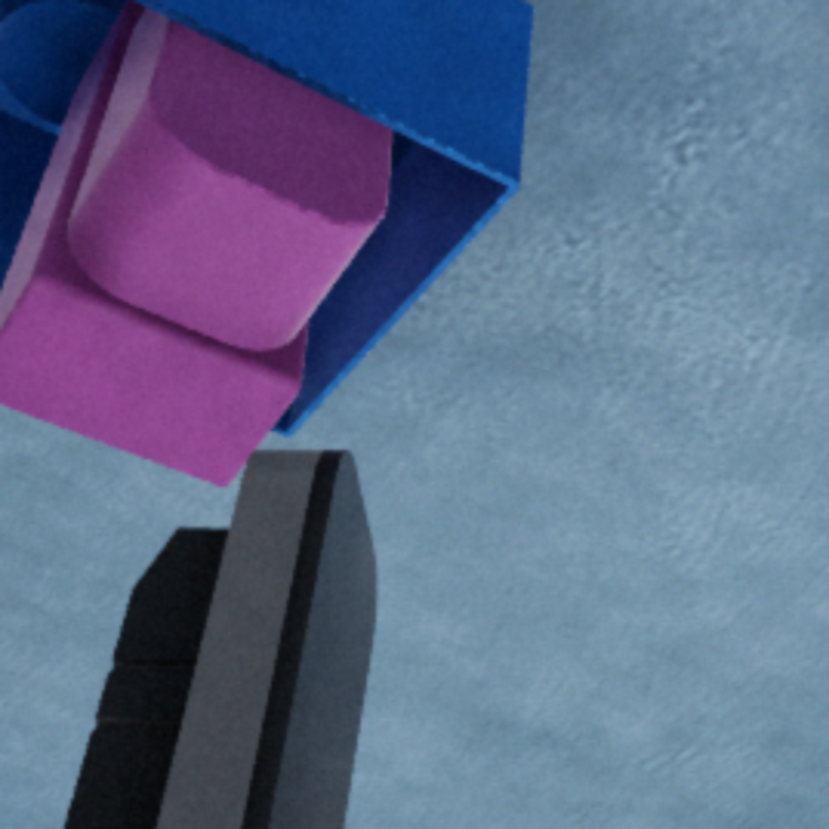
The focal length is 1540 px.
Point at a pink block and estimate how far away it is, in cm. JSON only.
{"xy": [152, 260], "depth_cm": 16.1}
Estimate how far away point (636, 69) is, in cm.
24.7
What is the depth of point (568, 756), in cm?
41.6
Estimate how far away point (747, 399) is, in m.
0.31
